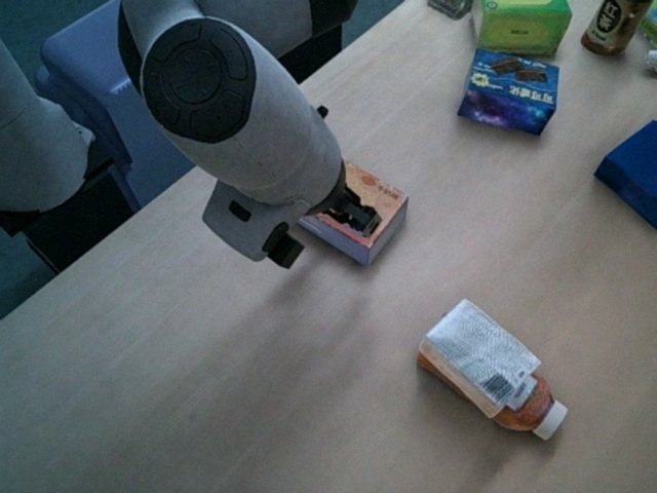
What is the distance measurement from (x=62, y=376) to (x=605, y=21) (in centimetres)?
91.2

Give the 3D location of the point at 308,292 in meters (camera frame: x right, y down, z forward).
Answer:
(-0.025, 0.057, 0.696)

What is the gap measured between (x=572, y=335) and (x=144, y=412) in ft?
1.658

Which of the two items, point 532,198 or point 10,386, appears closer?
point 10,386

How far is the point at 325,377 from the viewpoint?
25.26 inches

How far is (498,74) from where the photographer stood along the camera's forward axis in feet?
2.630

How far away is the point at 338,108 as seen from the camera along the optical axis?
0.850 metres

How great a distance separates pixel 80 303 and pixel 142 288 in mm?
76

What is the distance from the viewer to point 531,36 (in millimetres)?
873

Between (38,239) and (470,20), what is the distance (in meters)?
0.766

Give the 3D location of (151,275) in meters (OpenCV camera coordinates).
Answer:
(-0.226, 0.037, 0.711)

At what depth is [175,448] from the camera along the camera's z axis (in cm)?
60.5

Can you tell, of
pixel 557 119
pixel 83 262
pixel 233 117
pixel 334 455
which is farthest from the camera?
pixel 557 119

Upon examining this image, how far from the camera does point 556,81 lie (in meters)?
0.794

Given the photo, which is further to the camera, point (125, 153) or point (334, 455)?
point (125, 153)

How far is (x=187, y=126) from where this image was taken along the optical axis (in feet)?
1.044

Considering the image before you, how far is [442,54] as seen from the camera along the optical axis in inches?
35.65
